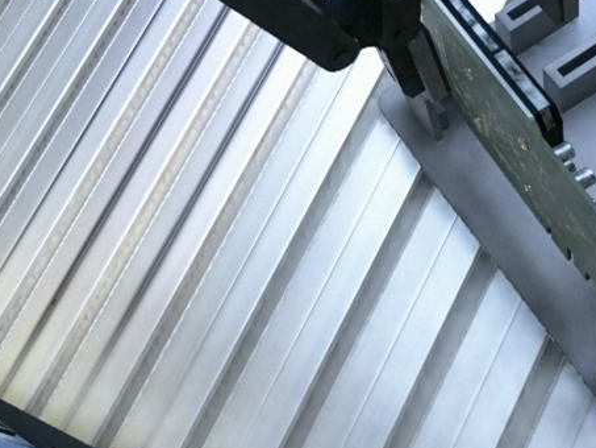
which one is more distant the expansion card at 537,154 or the spot at 95,106
Answer in a sentence. -> Of the expansion card at 537,154 and the spot at 95,106, the more remote from the camera is the spot at 95,106.
Tell me the distance from the viewpoint to the spot at 292,357. (in centimeters) Answer in a sentence. -> Measured from the camera, the spot at 292,357 is 41.1 cm away.
distance from the expansion card at 537,154 to the spot at 317,139? (in centimeters) Answer in a sentence. -> The 3D distance between the expansion card at 537,154 and the spot at 317,139 comes to 14.9 cm.
What's the camera's distance to the spot at 278,373? (in centimeters) Answer in a sentence. -> The camera is separated from the spot at 278,373 by 41.0 cm.
distance camera the spot at 134,414
(in centimeters) Answer in a sentence. -> From where the picture was taken, the spot at 134,414 is about 42.1 cm away.
How far back from the lens is the spot at 317,139? (in centimeters) Answer in a sentence. -> From the viewpoint of this photo, the spot at 317,139 is 44.8 cm away.
